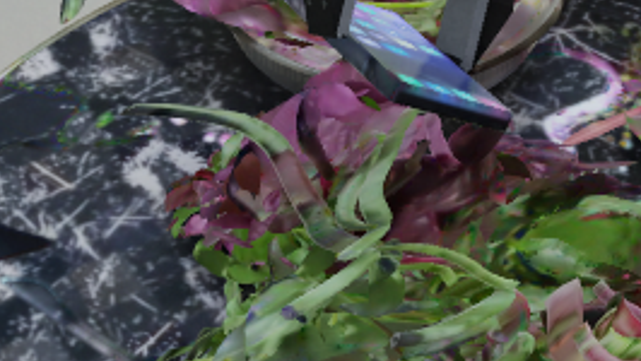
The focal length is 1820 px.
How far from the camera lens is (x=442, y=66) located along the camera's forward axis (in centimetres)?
87.6

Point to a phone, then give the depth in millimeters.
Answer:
(425, 75), 842 millimeters

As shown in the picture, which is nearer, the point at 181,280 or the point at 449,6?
the point at 449,6

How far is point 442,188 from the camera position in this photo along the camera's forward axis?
982 mm

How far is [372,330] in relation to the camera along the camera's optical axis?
3.016 ft

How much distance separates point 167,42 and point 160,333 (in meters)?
0.220

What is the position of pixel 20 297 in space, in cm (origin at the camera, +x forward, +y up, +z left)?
(100.0, -6.4, 16.5)

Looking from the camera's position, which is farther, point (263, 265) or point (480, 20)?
point (263, 265)

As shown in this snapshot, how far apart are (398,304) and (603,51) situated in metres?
0.301

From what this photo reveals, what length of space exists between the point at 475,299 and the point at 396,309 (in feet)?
0.158

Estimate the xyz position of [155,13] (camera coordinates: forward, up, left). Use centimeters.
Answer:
(114.2, 10.5, 10.4)

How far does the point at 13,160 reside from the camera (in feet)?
3.491

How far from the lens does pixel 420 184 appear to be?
0.978 metres

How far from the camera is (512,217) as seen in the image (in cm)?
97.4

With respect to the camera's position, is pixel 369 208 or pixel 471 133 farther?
pixel 471 133

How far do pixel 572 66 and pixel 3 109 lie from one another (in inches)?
13.63

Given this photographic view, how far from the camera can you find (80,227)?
1.032 meters

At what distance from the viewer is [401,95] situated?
2.668 feet
